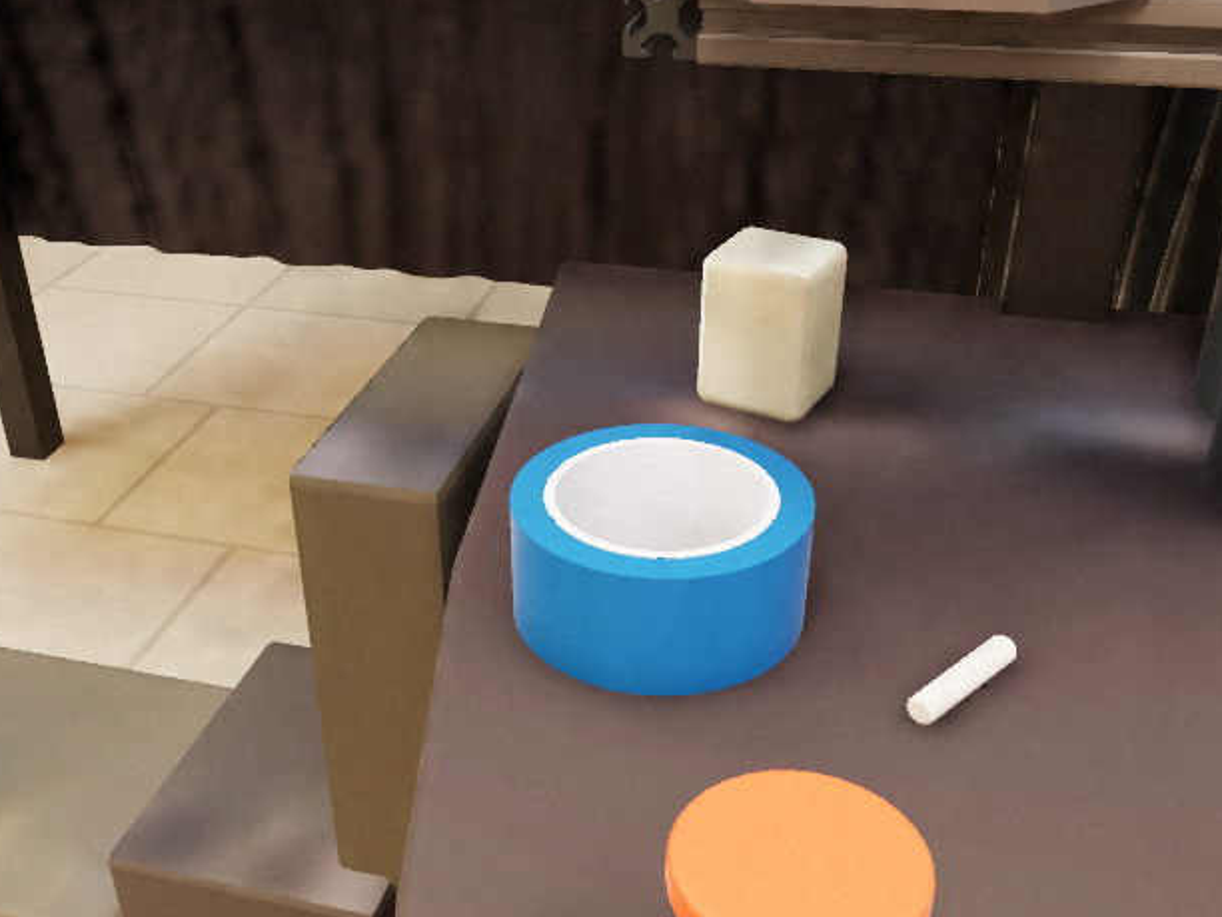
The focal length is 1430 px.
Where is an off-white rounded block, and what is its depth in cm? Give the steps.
Pixel: (767, 374)
Edges: (759, 415), (778, 231)
Size in pixels = √((778 - 759)² + (415 - 231)²) = 185 px
Actual size ≈ 7.8 cm
Distance from the camera = focal length · actual size / size in pixels = 1430 · 7.8 / 185 = 60.3 cm
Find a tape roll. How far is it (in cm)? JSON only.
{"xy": [673, 540], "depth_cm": 53.3}
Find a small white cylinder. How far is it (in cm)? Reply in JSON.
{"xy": [969, 672], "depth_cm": 45.6}
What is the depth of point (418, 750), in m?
0.752
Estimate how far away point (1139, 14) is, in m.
0.321
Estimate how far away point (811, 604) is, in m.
0.507
